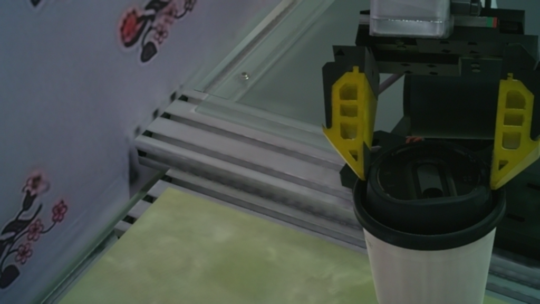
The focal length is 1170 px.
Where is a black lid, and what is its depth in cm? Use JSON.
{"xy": [420, 216], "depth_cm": 66.4}
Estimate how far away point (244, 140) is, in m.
1.093
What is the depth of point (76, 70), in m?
1.011
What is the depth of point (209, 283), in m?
0.941
